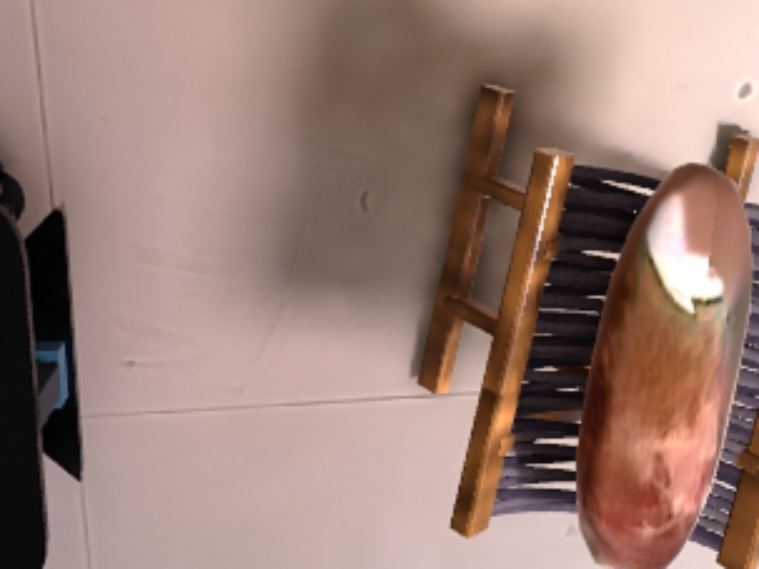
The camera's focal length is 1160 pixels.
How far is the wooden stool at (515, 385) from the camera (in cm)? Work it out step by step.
True size ≈ 31.7 cm
Endpoints: (484, 531), (566, 153)
Size in the image = √((566 - 484)² + (531 - 153)²) = 387 px
Depth = focal length · true size / size in the image = 1160 · 31.7 / 387 = 95.0 cm
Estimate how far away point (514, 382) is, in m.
0.905
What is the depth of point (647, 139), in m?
1.170
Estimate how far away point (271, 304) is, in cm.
117.2
